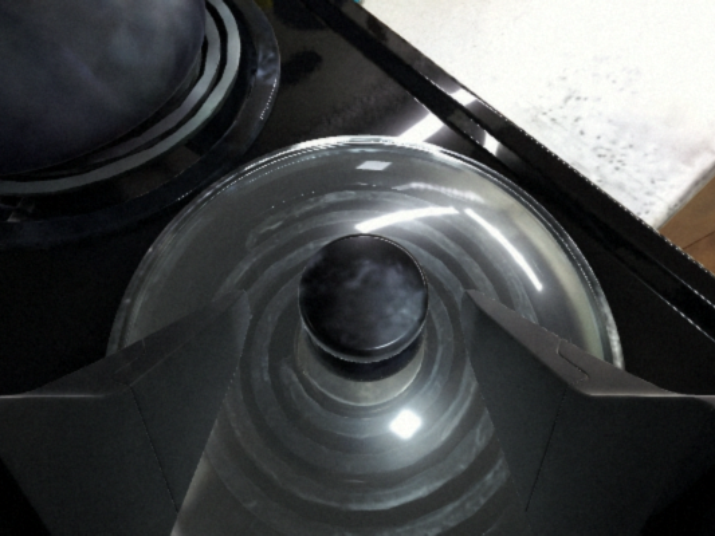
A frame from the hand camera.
Which sits further from the lens, pixel (569, 54) or pixel (54, 225)? Pixel (569, 54)
Guess how far pixel (164, 472) is from the lens. ~76 mm
Work out how far pixel (141, 113) is from the camera's viewpoint. ~186 mm
What is the distance between the camera and pixel (61, 221)? ~185 mm
What distance is there between pixel (569, 54) and pixel (173, 496)? ~384 mm
Which one is more in the foreground, pixel (173, 496) or pixel (103, 224)? Pixel (173, 496)
Give an estimate of the distance between pixel (54, 225) and pixel (164, 472). ~167 mm
How much is the distance from pixel (103, 224) to pixel (61, 221)? ~21 mm
